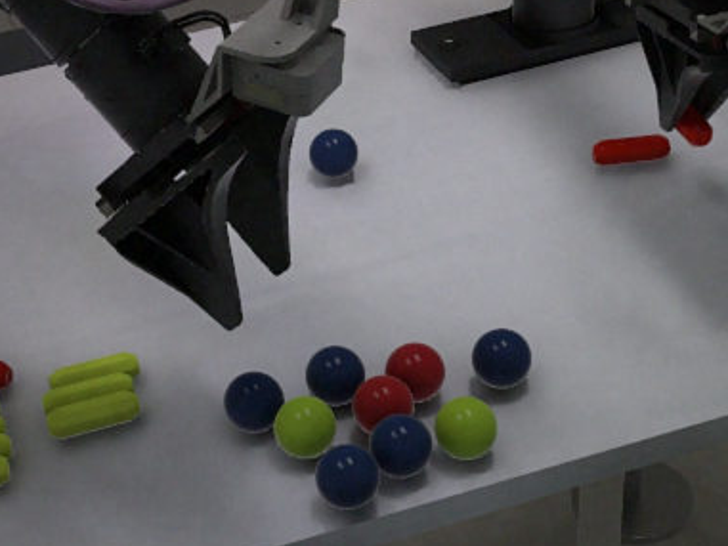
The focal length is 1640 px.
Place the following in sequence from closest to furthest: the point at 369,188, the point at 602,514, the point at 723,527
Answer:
the point at 369,188 < the point at 602,514 < the point at 723,527

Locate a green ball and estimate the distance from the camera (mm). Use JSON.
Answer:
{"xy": [467, 417], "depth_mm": 862}

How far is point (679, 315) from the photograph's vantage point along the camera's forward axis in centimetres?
97.9

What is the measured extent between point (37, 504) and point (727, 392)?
38.4 cm

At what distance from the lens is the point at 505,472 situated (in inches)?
34.34

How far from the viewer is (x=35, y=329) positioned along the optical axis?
0.998 meters

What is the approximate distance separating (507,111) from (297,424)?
0.404 m

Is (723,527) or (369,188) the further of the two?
(723,527)

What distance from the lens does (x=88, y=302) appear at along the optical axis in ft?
3.342

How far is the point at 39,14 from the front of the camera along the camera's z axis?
30.93 inches

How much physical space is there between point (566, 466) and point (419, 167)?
1.043 feet

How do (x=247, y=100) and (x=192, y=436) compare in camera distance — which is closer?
(x=247, y=100)

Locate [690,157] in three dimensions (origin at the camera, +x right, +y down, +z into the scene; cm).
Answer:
(22.3, -7.9, 112.6)

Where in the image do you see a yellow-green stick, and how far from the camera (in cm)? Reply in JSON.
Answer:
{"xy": [125, 363], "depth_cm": 94.0}

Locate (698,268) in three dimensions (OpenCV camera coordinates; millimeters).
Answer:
(207, -3, 1018)

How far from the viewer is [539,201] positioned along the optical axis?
1090 millimetres

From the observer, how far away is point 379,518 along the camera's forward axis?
84.9 cm

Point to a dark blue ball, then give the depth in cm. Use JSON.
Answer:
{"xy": [402, 436], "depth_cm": 85.2}

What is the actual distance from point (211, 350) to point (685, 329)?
0.918ft

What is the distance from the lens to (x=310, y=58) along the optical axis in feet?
2.436
